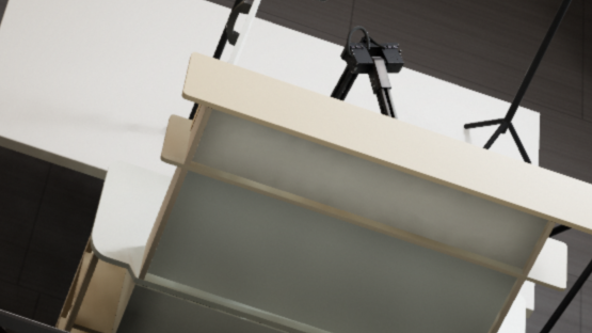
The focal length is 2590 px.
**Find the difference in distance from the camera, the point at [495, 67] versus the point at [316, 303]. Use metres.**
About 1.84 metres

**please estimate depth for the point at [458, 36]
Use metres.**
About 6.32 metres

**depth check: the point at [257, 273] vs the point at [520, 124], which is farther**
The point at [520, 124]

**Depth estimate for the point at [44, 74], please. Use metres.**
About 4.94 metres

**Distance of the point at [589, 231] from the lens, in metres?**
About 4.25 metres

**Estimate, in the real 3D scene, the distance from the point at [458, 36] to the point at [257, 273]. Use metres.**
About 2.04 metres

